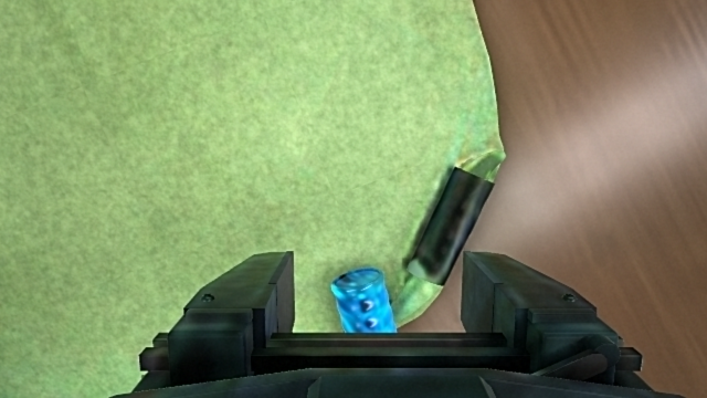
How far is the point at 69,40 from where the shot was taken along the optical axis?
0.610 feet

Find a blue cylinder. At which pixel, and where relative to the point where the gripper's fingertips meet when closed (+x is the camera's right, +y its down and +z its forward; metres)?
(371, 295), offset (0.000, 0.012, 0.043)

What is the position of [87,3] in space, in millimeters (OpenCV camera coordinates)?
(-104, -76, 183)

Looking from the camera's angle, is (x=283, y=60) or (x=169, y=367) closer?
(x=169, y=367)

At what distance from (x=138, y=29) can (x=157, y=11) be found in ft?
0.034

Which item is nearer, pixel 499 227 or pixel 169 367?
pixel 169 367

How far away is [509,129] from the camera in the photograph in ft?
0.642

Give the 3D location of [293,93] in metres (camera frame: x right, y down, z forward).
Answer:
(-0.024, -0.043, 0.190)

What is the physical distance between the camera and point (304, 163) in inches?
7.68

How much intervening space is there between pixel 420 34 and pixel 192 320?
0.142 m

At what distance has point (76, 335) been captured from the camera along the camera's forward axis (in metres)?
0.210

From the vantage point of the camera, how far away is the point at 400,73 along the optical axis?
0.189 meters

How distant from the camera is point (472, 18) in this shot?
0.603ft

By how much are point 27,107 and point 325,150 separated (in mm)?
122

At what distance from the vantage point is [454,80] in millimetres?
189

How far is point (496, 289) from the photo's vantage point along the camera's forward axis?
0.105m

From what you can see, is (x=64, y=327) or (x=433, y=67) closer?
(x=433, y=67)

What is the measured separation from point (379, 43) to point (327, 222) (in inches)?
3.00
